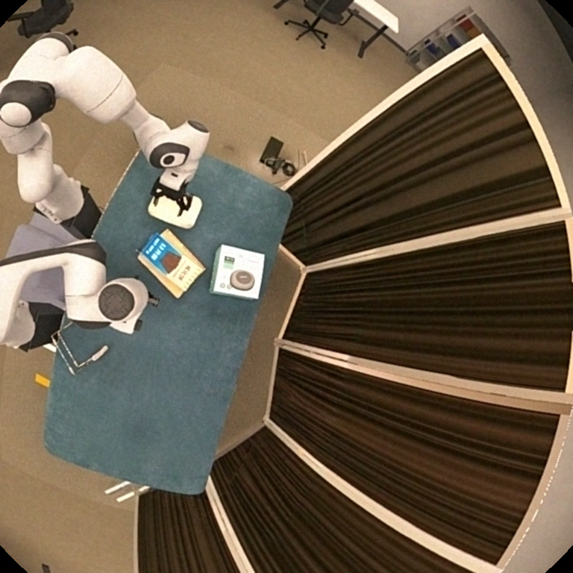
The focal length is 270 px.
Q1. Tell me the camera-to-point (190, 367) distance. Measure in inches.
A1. ~35.9 inches

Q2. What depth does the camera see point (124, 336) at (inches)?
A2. ~32.2 inches

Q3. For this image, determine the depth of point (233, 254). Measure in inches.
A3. ~36.3 inches

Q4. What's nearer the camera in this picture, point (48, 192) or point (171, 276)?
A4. point (48, 192)

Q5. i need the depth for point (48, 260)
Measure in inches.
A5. ~13.4 inches

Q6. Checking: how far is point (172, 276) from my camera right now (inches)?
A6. ~34.1 inches

